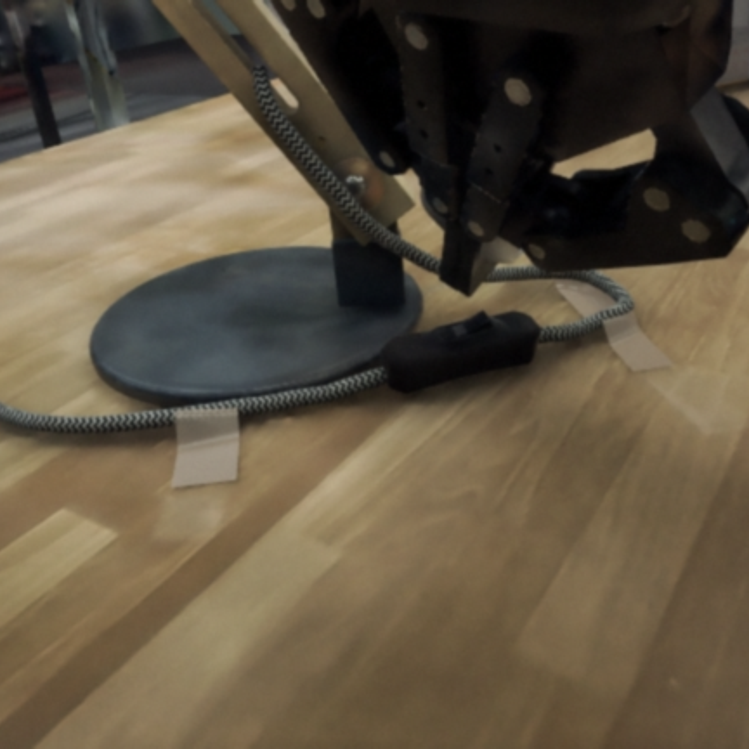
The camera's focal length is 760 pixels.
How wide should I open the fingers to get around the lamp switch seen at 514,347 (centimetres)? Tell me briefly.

roughly 2.1 cm

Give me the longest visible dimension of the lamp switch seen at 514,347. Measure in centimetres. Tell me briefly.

close to 6.2 cm

